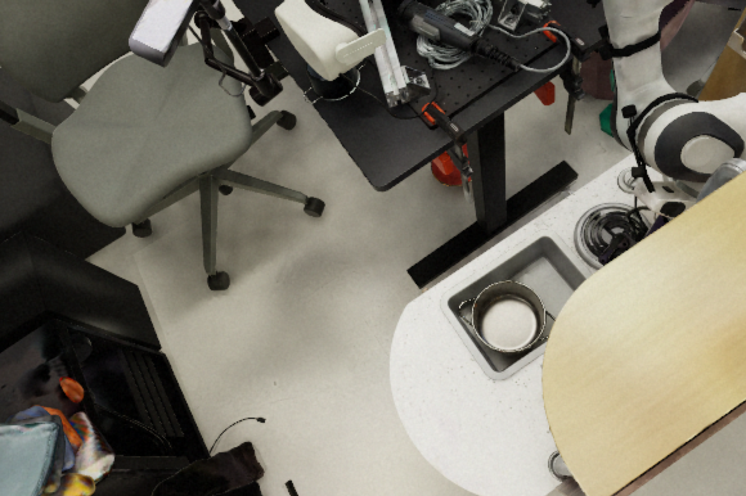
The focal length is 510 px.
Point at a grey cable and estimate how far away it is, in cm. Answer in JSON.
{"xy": [449, 9], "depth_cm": 96.1}
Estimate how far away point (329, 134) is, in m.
1.826
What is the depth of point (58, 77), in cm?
138.1
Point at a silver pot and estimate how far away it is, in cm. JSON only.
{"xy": [502, 309], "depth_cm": 97.5}
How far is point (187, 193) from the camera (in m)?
1.678
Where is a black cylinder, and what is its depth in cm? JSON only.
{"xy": [446, 27], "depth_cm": 90.9}
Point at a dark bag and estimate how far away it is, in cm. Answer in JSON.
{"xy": [243, 468], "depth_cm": 137.0}
